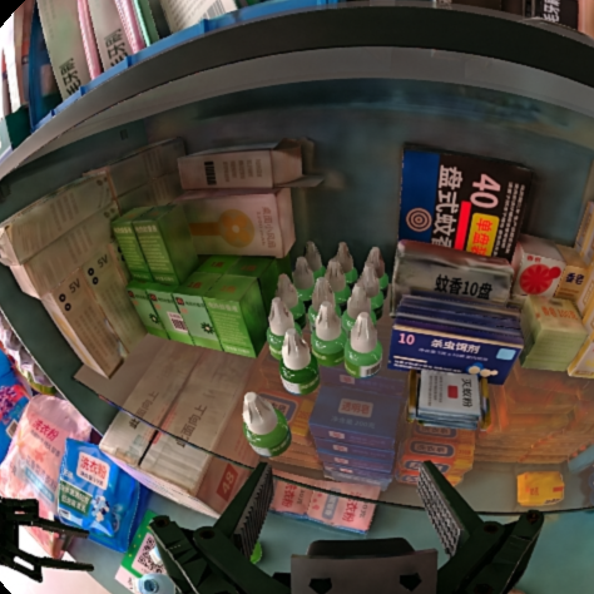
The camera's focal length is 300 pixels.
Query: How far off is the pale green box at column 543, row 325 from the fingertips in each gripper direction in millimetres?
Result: Right: 218 mm, up: 88 mm and forward: 98 mm.
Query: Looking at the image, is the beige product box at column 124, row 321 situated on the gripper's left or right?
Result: Left.
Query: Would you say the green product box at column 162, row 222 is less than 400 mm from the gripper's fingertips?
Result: Yes.
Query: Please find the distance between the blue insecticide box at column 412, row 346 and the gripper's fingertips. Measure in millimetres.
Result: 155 mm.
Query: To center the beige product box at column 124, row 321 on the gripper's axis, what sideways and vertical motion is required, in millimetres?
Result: Left: 291 mm and up: 91 mm.
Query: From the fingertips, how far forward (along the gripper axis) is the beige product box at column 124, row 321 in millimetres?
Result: 160 mm.
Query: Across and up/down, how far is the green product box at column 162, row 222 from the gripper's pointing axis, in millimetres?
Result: Left: 190 mm and up: 197 mm.
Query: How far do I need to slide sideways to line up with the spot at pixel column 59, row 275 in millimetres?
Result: Left: 308 mm.
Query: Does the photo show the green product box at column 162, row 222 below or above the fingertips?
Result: Above.
